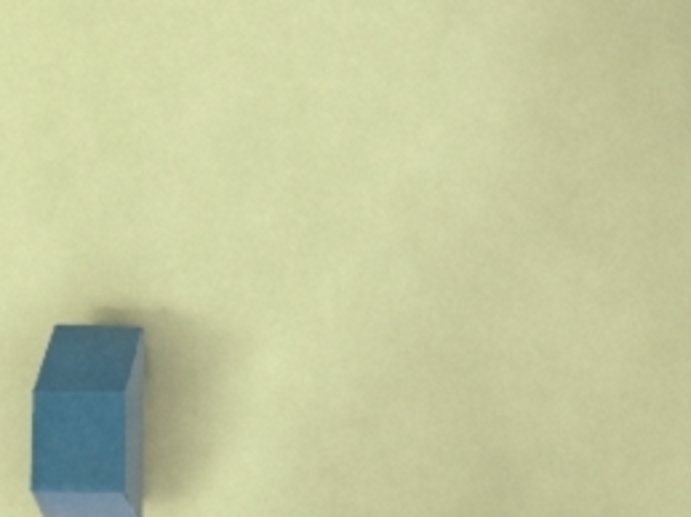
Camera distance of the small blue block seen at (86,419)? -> Depth: 13.7cm.
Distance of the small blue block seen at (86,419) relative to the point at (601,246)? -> Roughly 6.5cm in a straight line.
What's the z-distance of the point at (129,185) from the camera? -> Roughly 16.5cm.
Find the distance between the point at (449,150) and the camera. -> The camera is 16.7cm from the point at (449,150).
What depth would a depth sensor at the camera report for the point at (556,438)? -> About 16.7cm from the camera.
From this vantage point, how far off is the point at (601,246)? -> The camera is 16.8cm from the point at (601,246).
